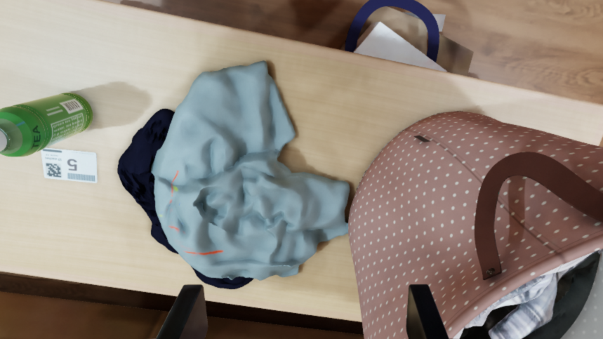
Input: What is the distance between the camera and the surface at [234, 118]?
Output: About 66.7 cm
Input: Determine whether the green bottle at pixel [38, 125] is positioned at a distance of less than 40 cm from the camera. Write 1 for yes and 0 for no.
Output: 0
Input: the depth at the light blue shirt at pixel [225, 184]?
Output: About 63.3 cm
